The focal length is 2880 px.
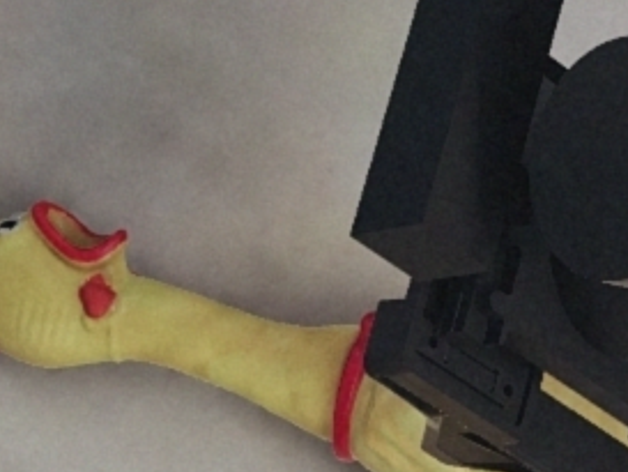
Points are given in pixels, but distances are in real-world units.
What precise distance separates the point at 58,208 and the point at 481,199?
0.990 ft

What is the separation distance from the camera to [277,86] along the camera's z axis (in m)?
1.03

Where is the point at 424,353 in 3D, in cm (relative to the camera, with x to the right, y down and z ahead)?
(2.9, 3.0, 74.5)

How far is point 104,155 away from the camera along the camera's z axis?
3.338 feet

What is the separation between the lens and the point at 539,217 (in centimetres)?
67.2

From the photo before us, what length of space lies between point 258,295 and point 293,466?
0.06 m

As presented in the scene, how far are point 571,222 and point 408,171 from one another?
0.160ft

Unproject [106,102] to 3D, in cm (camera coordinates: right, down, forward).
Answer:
(-7.4, -4.7, 102.6)

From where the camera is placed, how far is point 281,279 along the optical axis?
39.26 inches

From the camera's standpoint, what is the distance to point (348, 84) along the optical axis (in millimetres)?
1027

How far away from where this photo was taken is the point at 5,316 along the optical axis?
0.96m

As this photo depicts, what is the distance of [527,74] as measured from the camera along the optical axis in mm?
712

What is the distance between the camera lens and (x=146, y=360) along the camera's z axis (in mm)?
959

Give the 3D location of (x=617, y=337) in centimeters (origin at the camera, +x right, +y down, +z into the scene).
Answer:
(8.0, 2.7, 75.4)

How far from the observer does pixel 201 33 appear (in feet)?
3.40
